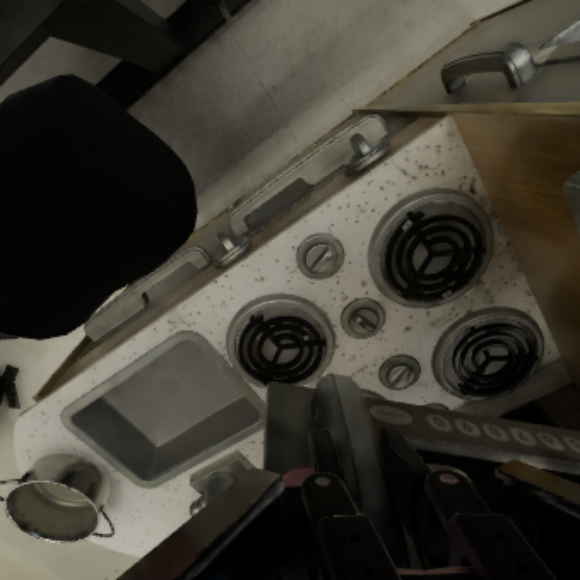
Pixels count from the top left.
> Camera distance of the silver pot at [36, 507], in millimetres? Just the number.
567
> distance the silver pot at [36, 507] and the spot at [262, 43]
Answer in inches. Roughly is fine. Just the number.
37
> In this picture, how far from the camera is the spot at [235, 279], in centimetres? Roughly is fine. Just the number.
47
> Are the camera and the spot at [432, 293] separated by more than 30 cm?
yes
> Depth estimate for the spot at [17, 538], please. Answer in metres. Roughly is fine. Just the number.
1.44
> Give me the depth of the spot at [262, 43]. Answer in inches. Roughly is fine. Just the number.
35
